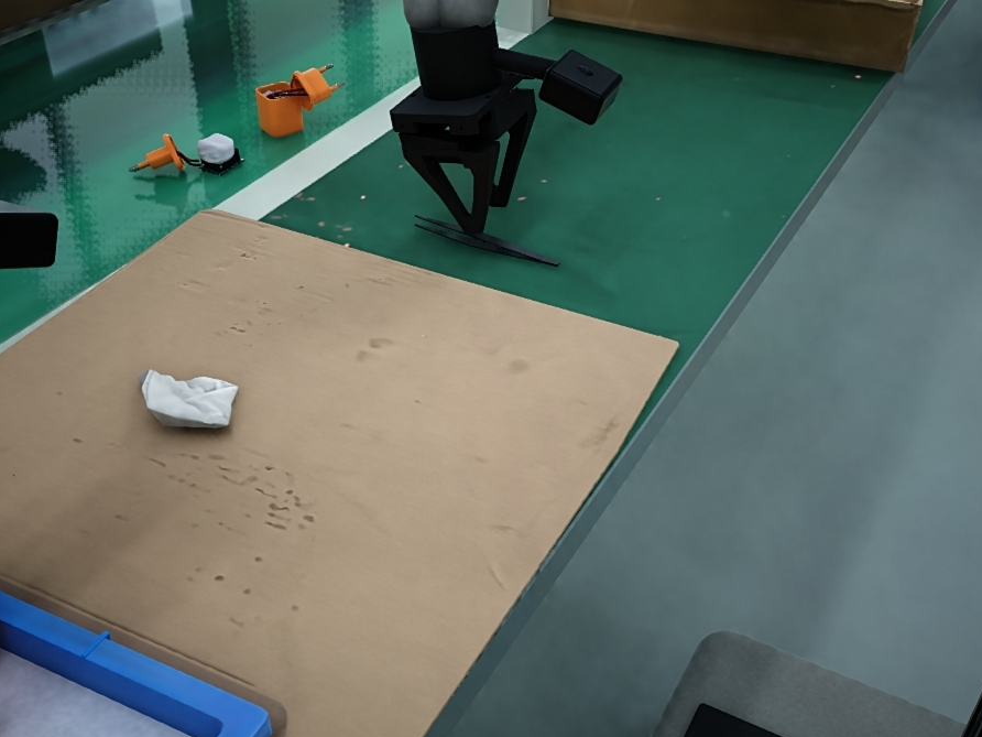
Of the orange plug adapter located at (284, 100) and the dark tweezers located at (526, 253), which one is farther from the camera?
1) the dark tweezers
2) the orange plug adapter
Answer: 2
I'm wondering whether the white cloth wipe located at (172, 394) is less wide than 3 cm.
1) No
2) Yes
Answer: 1
